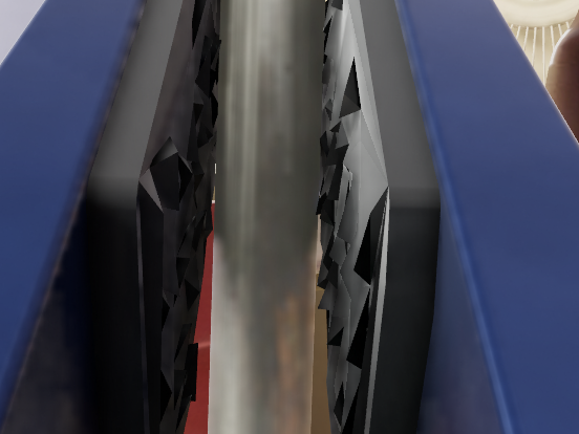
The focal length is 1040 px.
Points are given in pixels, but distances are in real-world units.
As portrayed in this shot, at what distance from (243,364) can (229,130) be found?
0.02 metres

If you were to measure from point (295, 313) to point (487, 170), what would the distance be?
0.134 feet

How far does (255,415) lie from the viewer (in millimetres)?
79

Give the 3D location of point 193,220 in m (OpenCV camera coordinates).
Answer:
(-0.005, 0.000, 0.059)

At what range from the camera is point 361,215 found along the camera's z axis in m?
0.04

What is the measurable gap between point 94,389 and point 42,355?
11 millimetres

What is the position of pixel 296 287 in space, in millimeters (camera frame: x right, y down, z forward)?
(0, 5, 79)

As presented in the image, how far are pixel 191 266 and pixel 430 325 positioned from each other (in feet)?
0.09

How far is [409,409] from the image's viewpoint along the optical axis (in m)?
0.04

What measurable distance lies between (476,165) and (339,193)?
0.074 ft

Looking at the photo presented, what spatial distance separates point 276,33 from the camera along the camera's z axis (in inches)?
3.02

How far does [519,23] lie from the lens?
666 mm

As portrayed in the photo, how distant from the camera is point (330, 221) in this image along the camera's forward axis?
0.07 meters

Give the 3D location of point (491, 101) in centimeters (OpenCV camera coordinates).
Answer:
(0.9, -0.5, 4.5)

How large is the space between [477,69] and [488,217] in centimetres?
1.3

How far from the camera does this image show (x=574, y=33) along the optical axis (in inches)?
13.80

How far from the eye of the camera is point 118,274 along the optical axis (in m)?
0.04

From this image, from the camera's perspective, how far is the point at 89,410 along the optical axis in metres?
0.04
